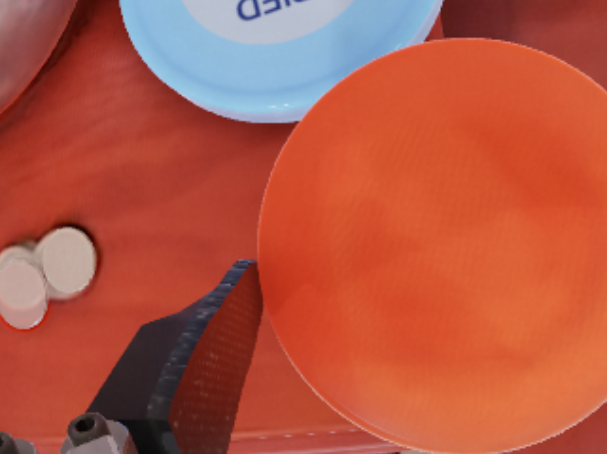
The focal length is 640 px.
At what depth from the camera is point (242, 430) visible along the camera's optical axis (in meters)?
0.216

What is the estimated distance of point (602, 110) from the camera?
0.383 ft

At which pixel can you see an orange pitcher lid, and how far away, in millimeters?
(458,180), 124 millimeters

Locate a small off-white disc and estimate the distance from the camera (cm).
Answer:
[65,271], 23.1 cm

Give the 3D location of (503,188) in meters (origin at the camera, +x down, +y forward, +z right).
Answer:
(-0.008, 0.122, 0.039)

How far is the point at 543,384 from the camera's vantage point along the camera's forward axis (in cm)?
12.1

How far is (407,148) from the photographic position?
12.5cm

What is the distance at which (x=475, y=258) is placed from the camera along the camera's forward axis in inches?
4.89

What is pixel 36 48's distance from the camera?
8.26 inches

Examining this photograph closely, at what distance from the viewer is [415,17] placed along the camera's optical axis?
191mm

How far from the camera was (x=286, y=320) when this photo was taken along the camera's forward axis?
0.429ft

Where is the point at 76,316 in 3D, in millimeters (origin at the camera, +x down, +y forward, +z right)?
(33, 232, -86)

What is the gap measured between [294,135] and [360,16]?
0.277ft

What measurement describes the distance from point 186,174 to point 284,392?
8.2cm

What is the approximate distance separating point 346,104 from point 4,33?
0.434 ft
